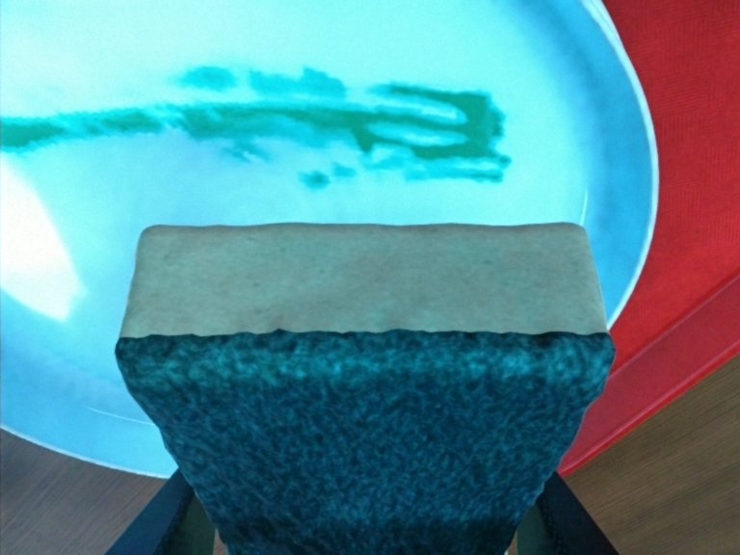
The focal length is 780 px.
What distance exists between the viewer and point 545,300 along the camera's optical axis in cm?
8.8

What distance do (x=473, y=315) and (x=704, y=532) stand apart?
1.120 ft

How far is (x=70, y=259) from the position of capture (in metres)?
0.197

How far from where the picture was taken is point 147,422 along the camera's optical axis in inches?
9.44

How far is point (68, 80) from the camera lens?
16.2cm

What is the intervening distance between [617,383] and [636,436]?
4.9 cm

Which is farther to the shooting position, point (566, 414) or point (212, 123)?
point (212, 123)

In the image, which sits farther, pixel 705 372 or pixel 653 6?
pixel 705 372

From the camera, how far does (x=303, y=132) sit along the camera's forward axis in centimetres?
17.4

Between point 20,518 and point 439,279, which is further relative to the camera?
point 20,518

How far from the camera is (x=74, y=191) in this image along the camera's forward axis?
18.2 centimetres

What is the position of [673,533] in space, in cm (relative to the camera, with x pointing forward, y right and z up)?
(37.1, 14.3, -12.1)

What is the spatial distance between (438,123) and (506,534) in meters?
0.096

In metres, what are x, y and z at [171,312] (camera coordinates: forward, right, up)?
(0.087, -0.022, -0.004)

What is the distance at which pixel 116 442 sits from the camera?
0.235m

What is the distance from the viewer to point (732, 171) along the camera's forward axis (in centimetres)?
21.3

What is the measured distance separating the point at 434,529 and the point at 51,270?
0.136m
